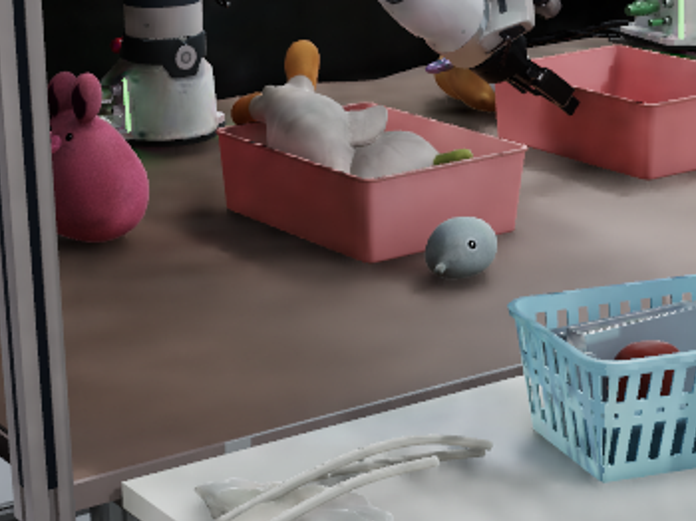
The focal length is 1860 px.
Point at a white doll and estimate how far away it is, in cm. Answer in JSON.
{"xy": [315, 140], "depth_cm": 218.7}
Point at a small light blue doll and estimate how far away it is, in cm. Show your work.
Location: (464, 257)
Edge pixels: (426, 247), (497, 247)
Size in pixels = 497 - 426 = 71 px
Real size ≈ 8.1 cm
Depth = focal length · real size / size in pixels = 1860 · 8.1 / 71 = 212.2 cm
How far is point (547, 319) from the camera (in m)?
1.653
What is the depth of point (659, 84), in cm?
263.6
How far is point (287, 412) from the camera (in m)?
1.707
